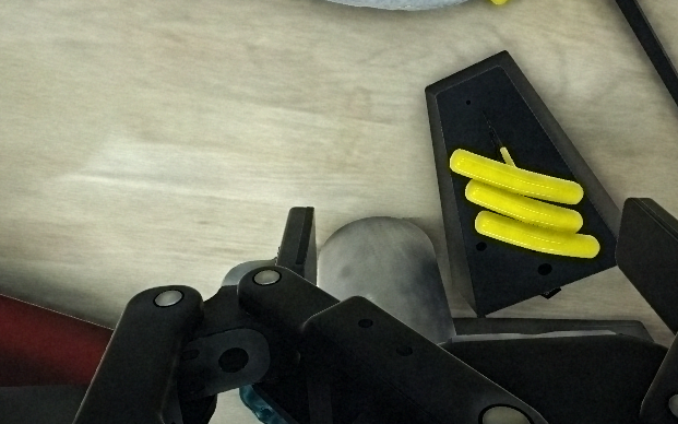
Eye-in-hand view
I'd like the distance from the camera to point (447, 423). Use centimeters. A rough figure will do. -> 7 cm
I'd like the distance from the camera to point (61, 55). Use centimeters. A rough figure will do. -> 36 cm
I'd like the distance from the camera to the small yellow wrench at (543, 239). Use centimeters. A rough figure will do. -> 31 cm
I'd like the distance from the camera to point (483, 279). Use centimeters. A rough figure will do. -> 44 cm
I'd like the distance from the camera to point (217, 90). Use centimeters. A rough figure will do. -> 38 cm
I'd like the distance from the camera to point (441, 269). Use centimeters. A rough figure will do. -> 49 cm
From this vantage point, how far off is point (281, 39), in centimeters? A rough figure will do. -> 36 cm
